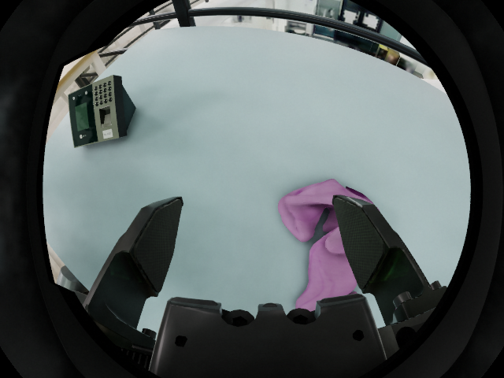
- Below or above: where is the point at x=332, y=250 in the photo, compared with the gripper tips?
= below
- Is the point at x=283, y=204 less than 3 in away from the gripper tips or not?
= no
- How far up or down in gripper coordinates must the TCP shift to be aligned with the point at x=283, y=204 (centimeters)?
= down by 9.8
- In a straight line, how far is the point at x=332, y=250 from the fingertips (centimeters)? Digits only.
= 16.5
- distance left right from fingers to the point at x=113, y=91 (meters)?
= left by 0.274
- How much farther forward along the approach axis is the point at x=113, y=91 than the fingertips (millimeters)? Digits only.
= 259
